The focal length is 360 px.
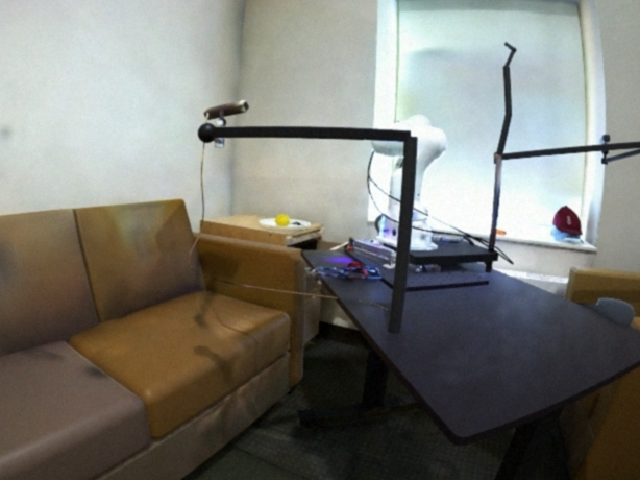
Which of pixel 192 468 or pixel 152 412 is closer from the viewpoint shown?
pixel 152 412

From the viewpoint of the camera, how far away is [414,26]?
2.031 metres

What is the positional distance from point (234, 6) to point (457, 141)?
1.694 metres

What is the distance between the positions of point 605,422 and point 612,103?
1.451 meters

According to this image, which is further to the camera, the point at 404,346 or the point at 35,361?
the point at 35,361

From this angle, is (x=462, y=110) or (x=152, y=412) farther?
(x=462, y=110)

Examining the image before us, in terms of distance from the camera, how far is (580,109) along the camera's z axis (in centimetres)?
166.7

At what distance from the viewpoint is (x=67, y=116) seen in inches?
48.94

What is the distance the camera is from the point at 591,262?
1.475m

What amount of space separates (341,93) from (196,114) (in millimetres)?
851

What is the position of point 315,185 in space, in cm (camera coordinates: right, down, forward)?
(-2.7, -31.6, 208.9)

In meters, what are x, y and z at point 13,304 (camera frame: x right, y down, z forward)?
(-0.974, 0.219, 0.861)

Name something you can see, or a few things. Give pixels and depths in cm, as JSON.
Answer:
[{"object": "maroon cap", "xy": [568, 218], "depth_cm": 158.9}]

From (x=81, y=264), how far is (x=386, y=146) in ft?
3.745

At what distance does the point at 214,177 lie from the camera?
219.5 centimetres

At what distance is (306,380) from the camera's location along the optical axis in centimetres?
172.5

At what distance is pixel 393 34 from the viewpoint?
6.796ft

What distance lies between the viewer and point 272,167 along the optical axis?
86.62 inches
